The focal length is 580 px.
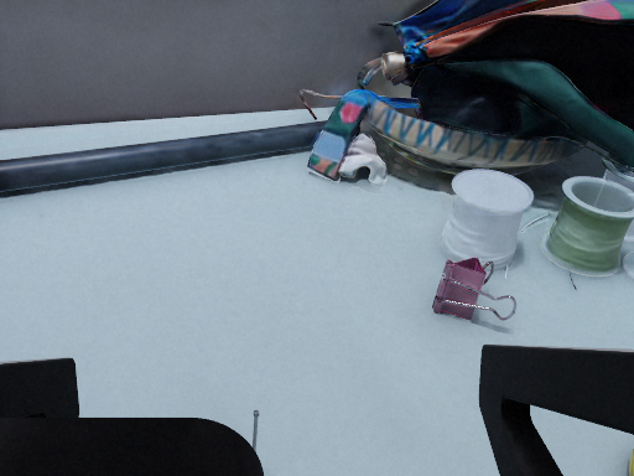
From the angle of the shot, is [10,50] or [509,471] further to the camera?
[10,50]

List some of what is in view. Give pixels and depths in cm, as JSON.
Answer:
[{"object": "white thread spool", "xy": [486, 197], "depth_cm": 34.0}, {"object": "green thread spool", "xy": [591, 241], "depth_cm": 35.1}, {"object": "pink binder clip", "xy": [460, 285], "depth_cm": 31.0}]

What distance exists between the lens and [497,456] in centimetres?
11.5

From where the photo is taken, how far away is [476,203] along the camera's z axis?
1.093 ft

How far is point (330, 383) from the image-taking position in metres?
0.274

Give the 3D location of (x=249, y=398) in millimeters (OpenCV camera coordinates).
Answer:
(-31, 73, 264)

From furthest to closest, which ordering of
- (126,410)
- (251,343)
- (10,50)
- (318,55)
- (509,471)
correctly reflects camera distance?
(318,55), (10,50), (251,343), (126,410), (509,471)

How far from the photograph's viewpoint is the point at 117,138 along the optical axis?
0.463 meters

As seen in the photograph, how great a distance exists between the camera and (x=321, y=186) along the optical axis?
42.6cm

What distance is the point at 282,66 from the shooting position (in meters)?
0.510

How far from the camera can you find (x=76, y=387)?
127 mm

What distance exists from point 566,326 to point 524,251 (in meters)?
0.070

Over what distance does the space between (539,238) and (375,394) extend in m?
0.187

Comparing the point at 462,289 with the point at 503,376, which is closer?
the point at 503,376

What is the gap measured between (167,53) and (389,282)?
27.3cm

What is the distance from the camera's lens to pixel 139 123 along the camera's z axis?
0.489 metres

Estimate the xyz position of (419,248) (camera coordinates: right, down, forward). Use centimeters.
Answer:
(6.6, 0.7, 37.1)

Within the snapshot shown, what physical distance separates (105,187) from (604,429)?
334 mm
